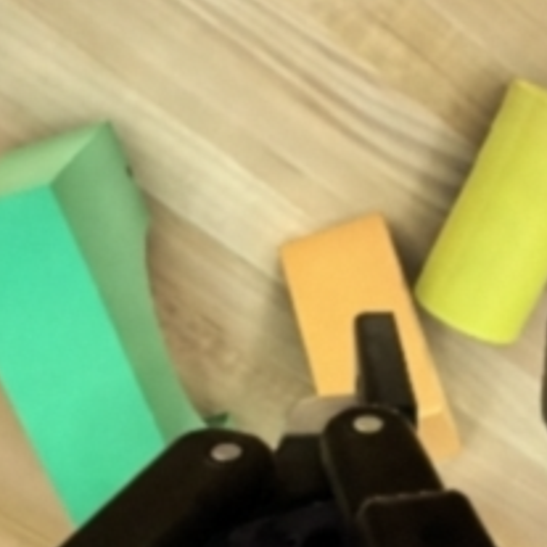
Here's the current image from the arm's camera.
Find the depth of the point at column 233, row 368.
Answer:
34.4 centimeters
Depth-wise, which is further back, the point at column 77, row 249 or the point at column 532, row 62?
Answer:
The point at column 532, row 62
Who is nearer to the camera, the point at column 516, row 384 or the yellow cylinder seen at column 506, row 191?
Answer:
The yellow cylinder seen at column 506, row 191
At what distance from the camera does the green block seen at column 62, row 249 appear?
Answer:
24.9 centimeters
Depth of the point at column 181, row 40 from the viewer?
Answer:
30.2 centimeters
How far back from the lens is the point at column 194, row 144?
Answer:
31.4 centimeters
